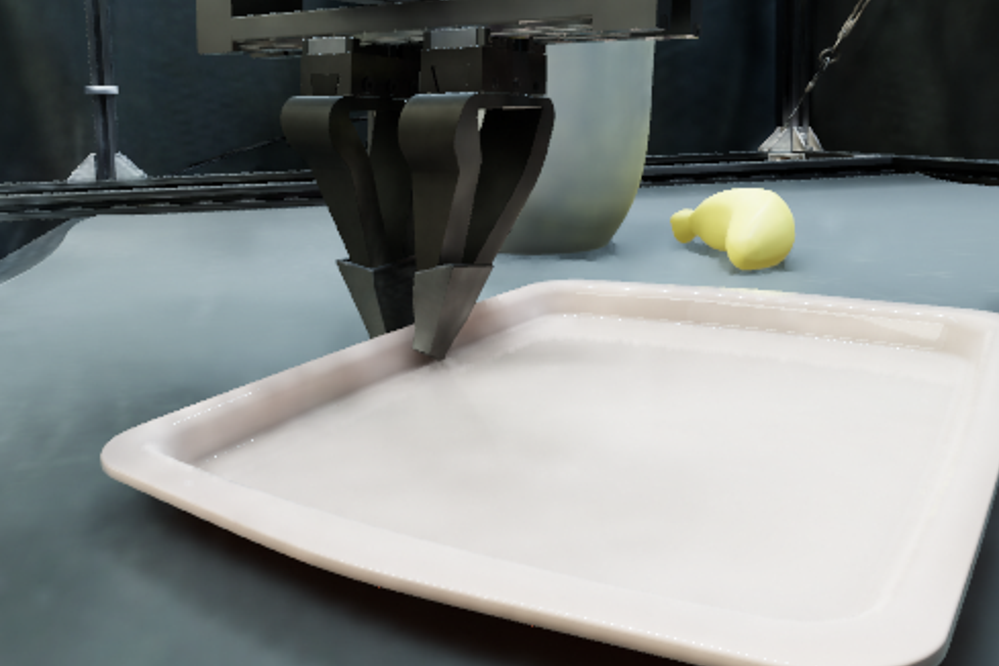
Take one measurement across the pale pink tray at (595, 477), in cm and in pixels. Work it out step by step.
True size ~ 15.5 cm
Edge pixels: (131, 429), (991, 508)
Size in pixels = sqrt((991 - 131)**2 + (508 - 429)**2) = 864 px
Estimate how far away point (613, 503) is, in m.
0.175
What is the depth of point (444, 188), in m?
0.249
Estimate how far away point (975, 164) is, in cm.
77.2
